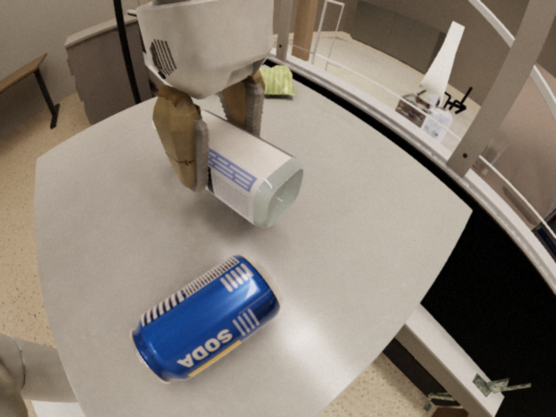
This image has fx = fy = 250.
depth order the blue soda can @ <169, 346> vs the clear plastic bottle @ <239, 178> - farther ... the clear plastic bottle
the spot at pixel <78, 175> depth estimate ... 30.7 cm
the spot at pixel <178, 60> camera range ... 11.7 cm
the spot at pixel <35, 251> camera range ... 102.6 cm
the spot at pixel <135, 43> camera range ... 138.5 cm
